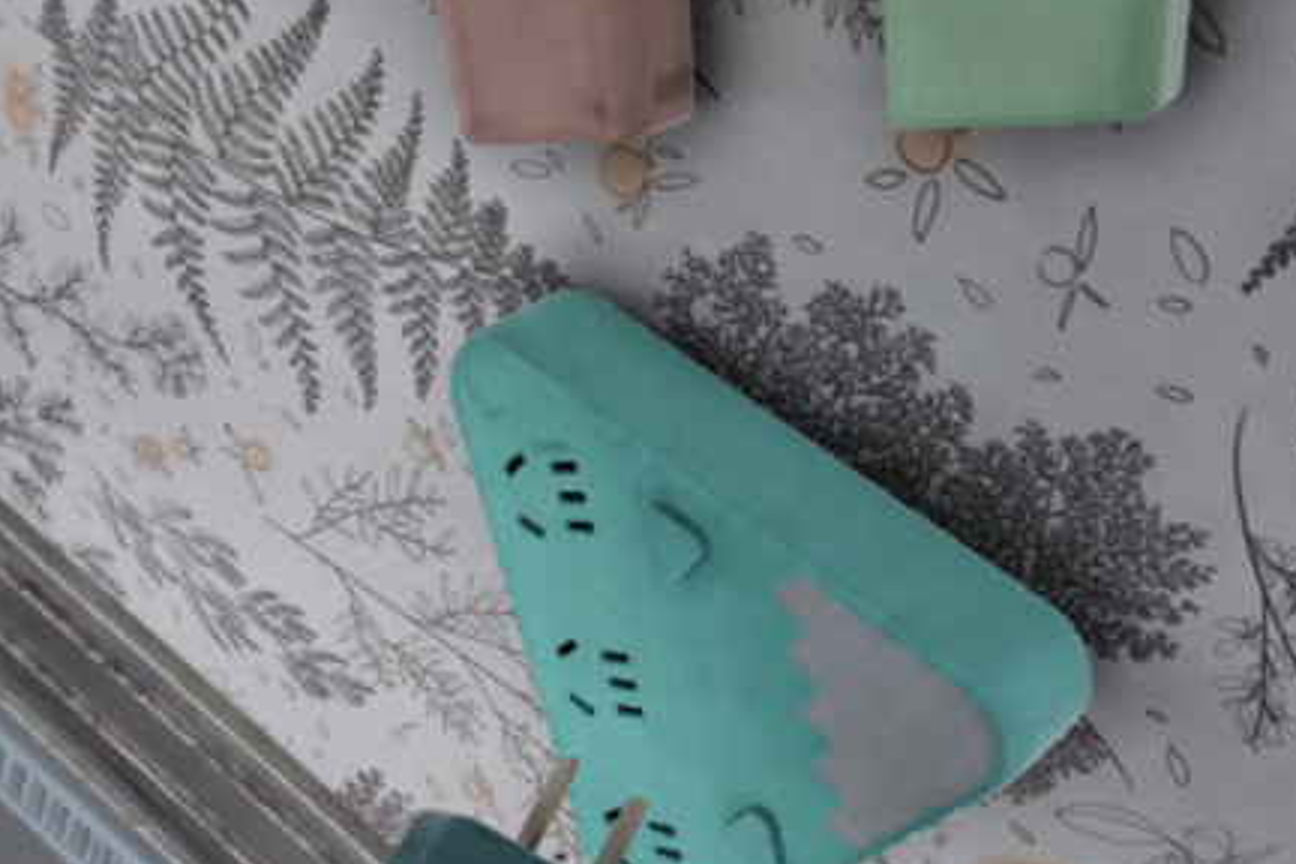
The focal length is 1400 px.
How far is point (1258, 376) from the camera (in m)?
0.23
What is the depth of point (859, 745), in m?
0.25
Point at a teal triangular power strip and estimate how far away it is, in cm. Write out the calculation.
Pixel: (664, 652)
Endpoints: (592, 294), (887, 851)
Apparent size = √((887 − 592)² + (851 − 294)²) = 630 px
Physical size ≈ 12.4 cm
Distance from the camera = focal length × physical size ÷ apparent size = 1400 × 12.4 ÷ 630 = 27.6 cm
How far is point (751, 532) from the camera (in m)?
0.25
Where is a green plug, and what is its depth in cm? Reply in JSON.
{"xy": [1060, 16], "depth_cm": 19.9}
